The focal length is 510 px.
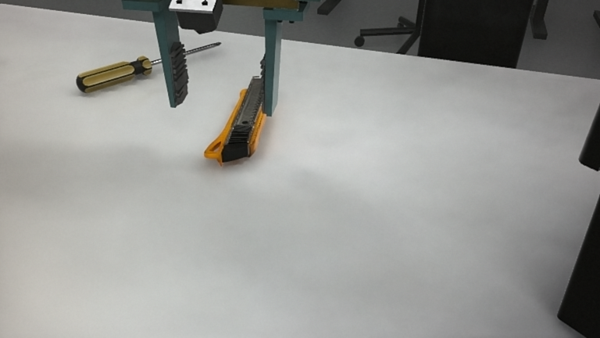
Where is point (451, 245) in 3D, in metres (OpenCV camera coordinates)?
(0.099, 0.050, 0.336)

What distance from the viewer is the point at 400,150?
435 mm

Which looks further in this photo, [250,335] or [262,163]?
[262,163]

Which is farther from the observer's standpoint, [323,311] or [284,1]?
[284,1]

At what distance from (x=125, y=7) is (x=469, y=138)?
0.301m

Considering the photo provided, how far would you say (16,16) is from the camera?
2.354 feet

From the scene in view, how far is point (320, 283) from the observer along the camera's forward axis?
0.306 meters

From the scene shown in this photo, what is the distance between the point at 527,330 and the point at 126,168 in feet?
0.989

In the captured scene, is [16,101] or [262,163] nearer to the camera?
[262,163]

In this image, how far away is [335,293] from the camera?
11.77 inches

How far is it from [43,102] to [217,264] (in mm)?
296

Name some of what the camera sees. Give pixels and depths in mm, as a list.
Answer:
- screwdriver (126,74): 533 mm
- utility knife (246,122): 443 mm

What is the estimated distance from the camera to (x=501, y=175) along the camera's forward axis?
40.6cm

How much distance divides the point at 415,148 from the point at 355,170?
0.212 ft

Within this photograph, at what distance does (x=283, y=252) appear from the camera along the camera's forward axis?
1.075ft

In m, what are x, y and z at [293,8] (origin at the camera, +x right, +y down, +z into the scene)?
(-0.004, -0.105, 0.336)

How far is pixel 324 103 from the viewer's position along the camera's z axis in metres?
0.507

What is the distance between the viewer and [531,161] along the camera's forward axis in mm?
424
